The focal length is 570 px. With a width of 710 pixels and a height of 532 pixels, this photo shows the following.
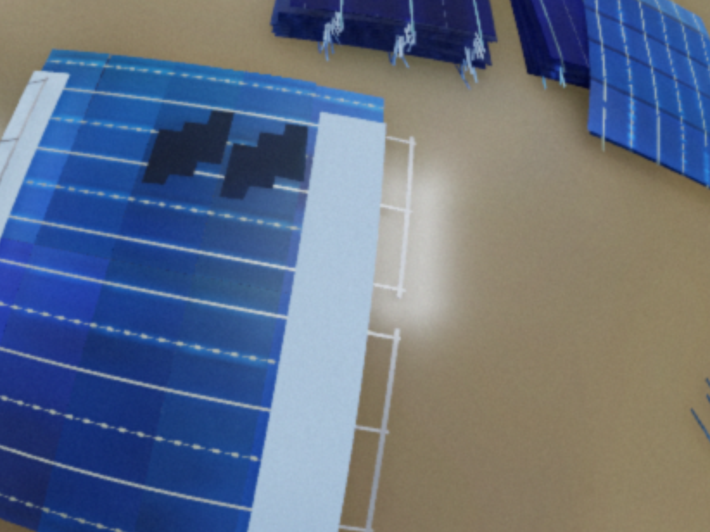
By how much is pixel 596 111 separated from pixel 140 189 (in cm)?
23.1

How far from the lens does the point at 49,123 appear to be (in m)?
0.227

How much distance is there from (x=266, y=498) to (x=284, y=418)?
0.029 meters

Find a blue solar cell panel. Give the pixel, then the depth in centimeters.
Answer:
[173, 372], 19.5 centimeters

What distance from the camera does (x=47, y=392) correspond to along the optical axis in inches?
7.17

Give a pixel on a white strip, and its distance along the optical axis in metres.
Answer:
(323,380), 0.203 metres

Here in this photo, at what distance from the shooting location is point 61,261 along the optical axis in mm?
203

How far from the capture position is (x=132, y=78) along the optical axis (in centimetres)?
24.5

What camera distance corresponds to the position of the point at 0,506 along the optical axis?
162 mm

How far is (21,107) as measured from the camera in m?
0.227

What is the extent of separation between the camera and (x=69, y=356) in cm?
18.9

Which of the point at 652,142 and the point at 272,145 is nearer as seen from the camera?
the point at 272,145

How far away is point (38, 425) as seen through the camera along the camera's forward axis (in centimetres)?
17.7

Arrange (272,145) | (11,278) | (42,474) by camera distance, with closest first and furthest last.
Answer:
1. (42,474)
2. (11,278)
3. (272,145)

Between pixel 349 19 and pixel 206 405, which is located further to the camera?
pixel 349 19

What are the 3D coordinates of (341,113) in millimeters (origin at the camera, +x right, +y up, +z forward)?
(-5, 70, 255)

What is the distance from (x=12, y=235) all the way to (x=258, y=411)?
12.4 cm

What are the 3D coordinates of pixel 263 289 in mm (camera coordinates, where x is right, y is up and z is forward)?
(-35, -9, 214)
